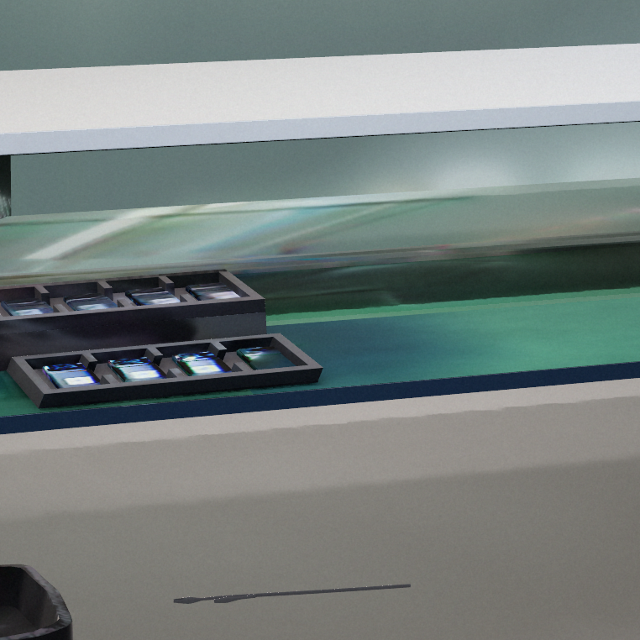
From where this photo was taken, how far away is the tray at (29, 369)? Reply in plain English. Approximately 414 cm.
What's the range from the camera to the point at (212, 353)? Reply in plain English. 429 cm, roughly.
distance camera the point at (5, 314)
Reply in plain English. Approximately 432 cm.
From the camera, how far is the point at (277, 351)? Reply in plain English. Close to 431 cm.
